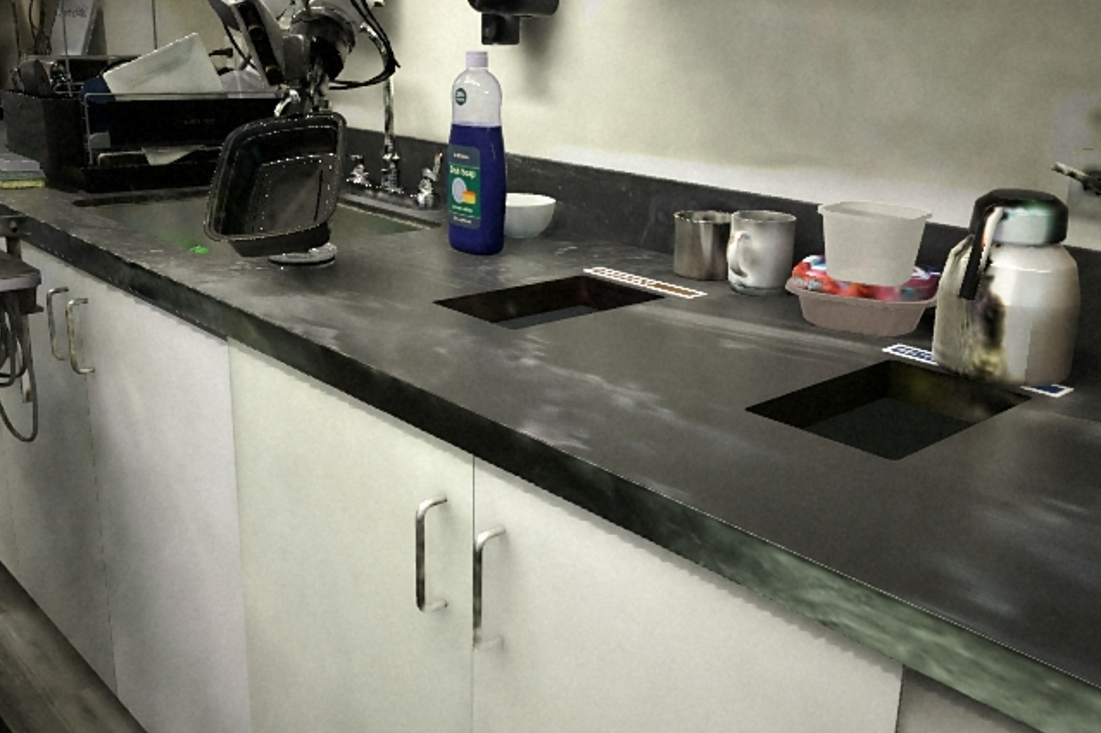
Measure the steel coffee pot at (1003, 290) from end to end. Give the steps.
True size ≈ 18.1 cm
Endpoints: (999, 384), (1021, 188)
Size in the image = sqrt((1021 - 999)^2 + (384 - 188)^2) = 197 px
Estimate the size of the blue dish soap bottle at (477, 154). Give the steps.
True size ≈ 26.8 cm
Endpoints: (477, 50), (477, 255)
Size in the image = 255 - 50 = 205 px
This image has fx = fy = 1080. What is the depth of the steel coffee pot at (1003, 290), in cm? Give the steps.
Distance from the camera = focal length * true size / size in the image = 1080 * 18.1 / 197 = 99.2 cm
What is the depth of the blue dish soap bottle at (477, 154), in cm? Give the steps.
Distance from the camera = focal length * true size / size in the image = 1080 * 26.8 / 205 = 141.2 cm
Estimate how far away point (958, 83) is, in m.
1.179
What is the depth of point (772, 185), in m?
1.381
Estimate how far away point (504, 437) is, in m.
0.852
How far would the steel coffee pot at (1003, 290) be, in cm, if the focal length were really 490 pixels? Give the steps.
Distance from the camera = focal length * true size / size in the image = 490 * 18.1 / 197 = 45.0 cm
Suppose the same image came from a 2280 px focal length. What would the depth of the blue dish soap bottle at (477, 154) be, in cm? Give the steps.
Distance from the camera = focal length * true size / size in the image = 2280 * 26.8 / 205 = 298.1 cm
